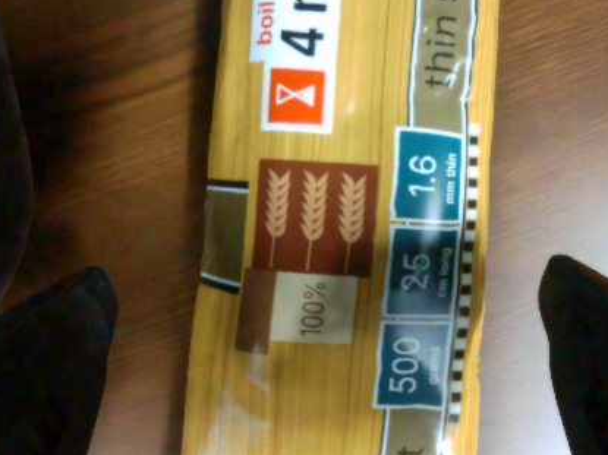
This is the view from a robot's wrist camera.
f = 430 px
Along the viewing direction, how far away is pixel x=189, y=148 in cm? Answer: 14.9
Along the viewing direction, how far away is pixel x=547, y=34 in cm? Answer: 13.3
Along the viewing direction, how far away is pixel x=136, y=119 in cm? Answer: 15.1
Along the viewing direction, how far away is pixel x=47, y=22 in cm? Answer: 15.4
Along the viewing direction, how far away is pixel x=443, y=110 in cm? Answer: 10.9
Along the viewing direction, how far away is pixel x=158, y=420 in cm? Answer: 15.1
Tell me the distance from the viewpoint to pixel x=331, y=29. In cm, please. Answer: 10.7
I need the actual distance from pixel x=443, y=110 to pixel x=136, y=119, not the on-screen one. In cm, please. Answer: 10.2
